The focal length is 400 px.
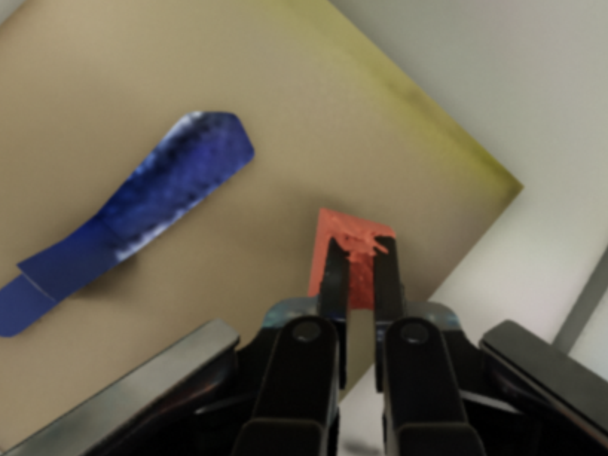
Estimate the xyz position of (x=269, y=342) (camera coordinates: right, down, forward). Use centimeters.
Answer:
(-0.6, 2.2, 9.0)

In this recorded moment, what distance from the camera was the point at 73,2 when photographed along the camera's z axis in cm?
13.9

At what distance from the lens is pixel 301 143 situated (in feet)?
0.489

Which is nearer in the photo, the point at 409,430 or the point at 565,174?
the point at 409,430

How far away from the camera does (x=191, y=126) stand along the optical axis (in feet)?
0.477

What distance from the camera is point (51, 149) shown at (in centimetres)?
15.0

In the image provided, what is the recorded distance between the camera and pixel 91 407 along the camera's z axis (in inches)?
2.88

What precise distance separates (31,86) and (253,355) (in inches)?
4.87

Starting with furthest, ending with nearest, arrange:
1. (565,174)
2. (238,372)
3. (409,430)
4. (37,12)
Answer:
(565,174) > (37,12) > (238,372) > (409,430)

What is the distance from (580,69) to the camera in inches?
6.23

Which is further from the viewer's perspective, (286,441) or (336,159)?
(336,159)

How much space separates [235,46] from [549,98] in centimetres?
13.9

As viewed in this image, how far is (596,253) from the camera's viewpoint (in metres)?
0.177

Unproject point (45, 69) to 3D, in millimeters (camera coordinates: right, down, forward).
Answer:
(-85, -56, 144)

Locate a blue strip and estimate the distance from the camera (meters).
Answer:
[199,162], 0.148 meters

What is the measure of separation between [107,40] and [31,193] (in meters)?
0.058

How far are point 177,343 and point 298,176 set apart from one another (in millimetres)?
83

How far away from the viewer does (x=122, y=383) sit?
0.077 m
